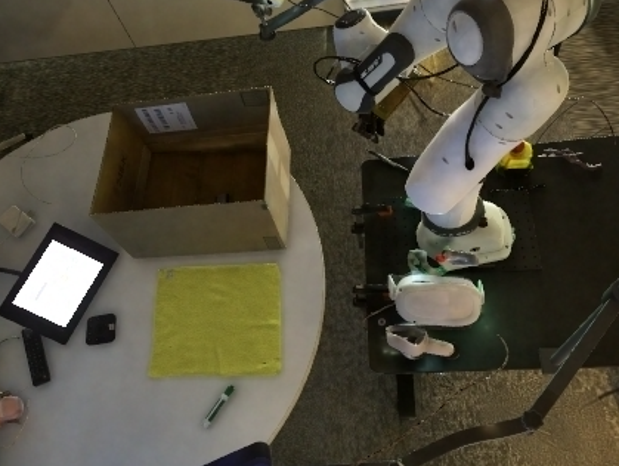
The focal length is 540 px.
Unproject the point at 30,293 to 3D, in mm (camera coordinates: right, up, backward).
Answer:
(-783, -170, -1499)

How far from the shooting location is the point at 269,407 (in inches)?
52.59

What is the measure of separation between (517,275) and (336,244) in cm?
111.3

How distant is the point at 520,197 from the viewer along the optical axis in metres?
1.37

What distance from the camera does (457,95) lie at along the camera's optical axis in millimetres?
2601

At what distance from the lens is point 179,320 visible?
1.48m

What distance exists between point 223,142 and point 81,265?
561 millimetres

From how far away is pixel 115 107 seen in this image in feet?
5.08

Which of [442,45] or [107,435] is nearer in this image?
[442,45]

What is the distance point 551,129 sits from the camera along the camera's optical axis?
2.43 m

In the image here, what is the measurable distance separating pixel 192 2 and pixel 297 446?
88.16 inches

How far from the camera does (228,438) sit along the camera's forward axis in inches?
51.81

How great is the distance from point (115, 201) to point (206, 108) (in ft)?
1.20

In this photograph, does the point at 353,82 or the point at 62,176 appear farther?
the point at 62,176

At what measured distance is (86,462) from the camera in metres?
1.34

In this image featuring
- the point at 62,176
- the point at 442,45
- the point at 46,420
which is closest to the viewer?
the point at 442,45

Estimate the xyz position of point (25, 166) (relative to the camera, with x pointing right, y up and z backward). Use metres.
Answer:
(-0.970, 0.227, -1.842)
